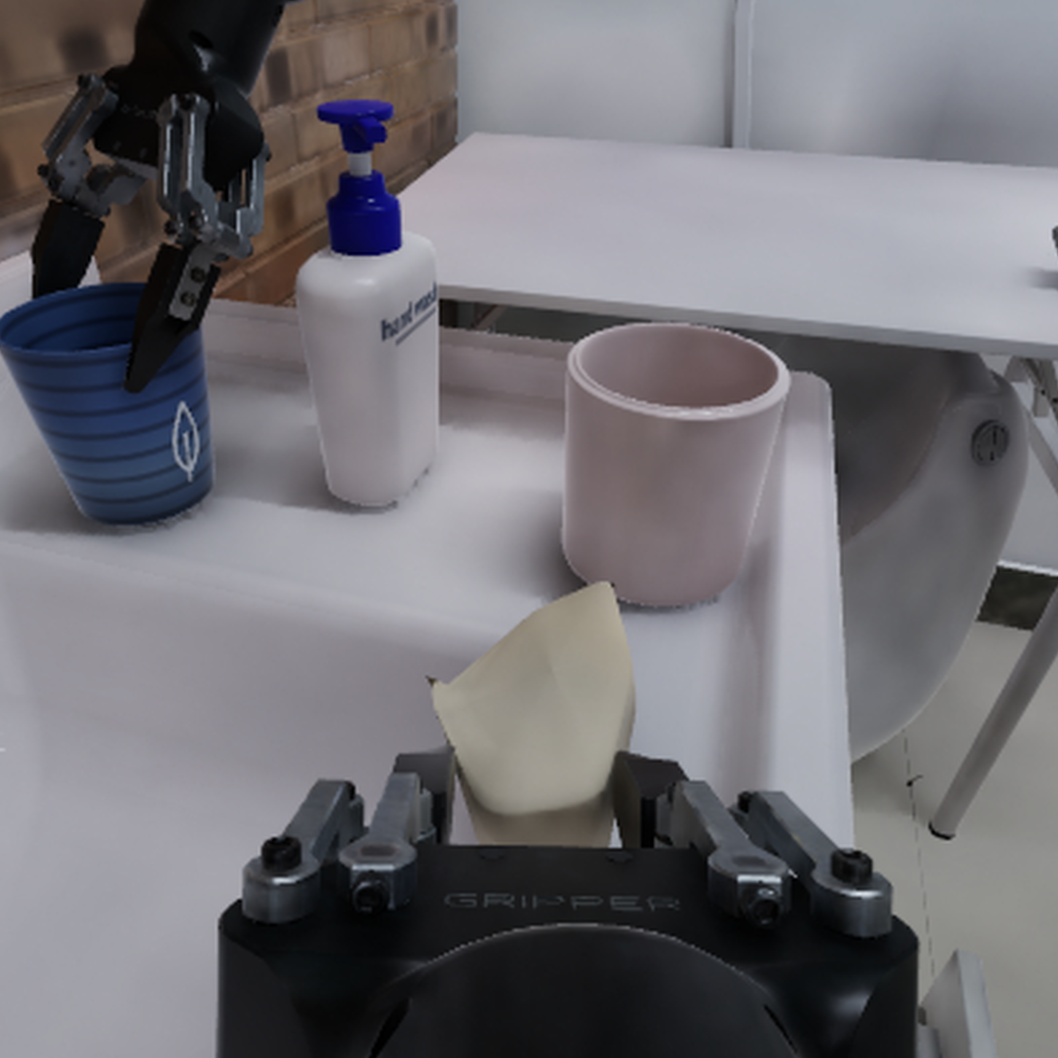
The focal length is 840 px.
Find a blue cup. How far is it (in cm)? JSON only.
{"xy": [117, 456], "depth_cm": 35.3}
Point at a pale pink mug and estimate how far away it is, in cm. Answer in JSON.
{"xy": [698, 461], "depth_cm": 29.4}
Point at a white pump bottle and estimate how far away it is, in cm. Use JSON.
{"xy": [356, 300], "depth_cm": 33.0}
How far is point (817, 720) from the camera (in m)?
0.26
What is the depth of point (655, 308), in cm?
68.3
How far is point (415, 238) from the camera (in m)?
0.37
